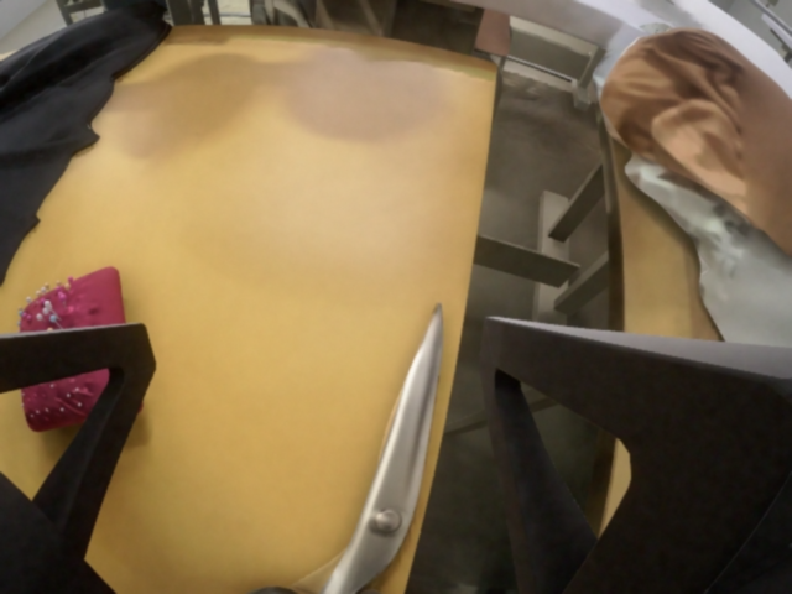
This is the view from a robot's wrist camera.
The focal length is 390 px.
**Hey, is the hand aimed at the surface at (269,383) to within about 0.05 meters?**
no

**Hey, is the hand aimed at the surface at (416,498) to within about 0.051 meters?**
no

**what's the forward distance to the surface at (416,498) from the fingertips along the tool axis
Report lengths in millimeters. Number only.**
41

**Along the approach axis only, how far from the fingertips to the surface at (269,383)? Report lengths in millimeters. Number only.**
82

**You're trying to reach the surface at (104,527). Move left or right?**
left

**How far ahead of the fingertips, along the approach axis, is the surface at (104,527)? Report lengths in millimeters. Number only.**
8

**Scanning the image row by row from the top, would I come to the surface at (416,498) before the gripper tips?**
no

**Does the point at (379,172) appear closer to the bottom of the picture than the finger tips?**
no

